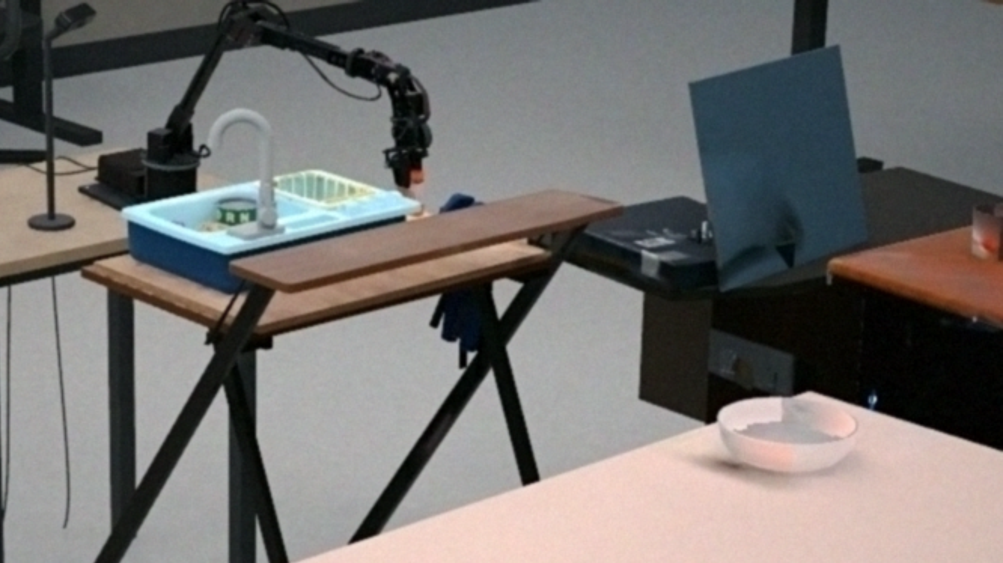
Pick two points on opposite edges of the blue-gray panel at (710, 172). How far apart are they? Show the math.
True span ≈ 33.4 cm
Edges: (688, 84), (740, 285)
Span in pixels = √((740 − 688)² + (285 − 84)²) = 208 px
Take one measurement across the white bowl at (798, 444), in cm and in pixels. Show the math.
True span ≈ 16.6 cm
Edges: (719, 434), (855, 434)
Span in pixels = 855 − 719 = 136 px
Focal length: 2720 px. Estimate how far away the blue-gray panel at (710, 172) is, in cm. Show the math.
Depth = focal length × true span ÷ span in pixels = 2720 × 33.4 ÷ 208 = 436.8 cm
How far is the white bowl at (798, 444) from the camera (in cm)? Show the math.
Depth = focal length × true span ÷ span in pixels = 2720 × 16.6 ÷ 136 = 332.0 cm
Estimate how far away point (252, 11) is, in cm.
429.6
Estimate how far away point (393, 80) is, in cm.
418.7
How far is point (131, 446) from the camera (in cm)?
495.8
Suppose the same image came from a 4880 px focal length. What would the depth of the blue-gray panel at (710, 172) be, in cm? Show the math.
Depth = focal length × true span ÷ span in pixels = 4880 × 33.4 ÷ 208 = 783.6 cm
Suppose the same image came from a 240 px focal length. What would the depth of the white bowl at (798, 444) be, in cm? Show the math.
Depth = focal length × true span ÷ span in pixels = 240 × 16.6 ÷ 136 = 29.3 cm
